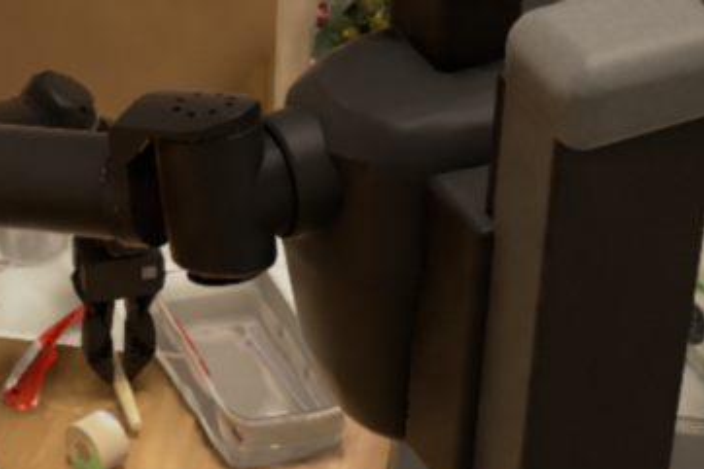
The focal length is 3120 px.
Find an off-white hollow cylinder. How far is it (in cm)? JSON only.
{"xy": [88, 442], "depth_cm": 299.9}
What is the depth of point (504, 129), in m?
2.336
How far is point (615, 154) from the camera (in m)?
2.302
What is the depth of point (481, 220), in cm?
240.4
